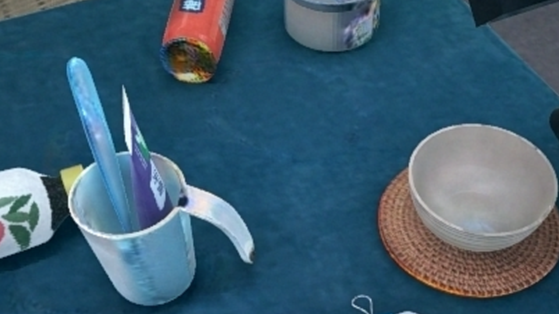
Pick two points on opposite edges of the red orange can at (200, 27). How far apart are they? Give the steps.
Real size ≈ 5.5 cm
Endpoints: (168, 20), (225, 34)
Apparent size = √((225 − 168)² + (34 − 20)²) = 59 px
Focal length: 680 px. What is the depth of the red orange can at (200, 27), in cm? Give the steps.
Depth = focal length × real size / apparent size = 680 × 5.5 / 59 = 63.4 cm
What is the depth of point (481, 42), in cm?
73.0
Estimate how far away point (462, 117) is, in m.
0.661
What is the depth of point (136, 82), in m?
0.678
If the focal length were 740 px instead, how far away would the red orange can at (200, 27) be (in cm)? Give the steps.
Depth = focal length × real size / apparent size = 740 × 5.5 / 59 = 69.0 cm
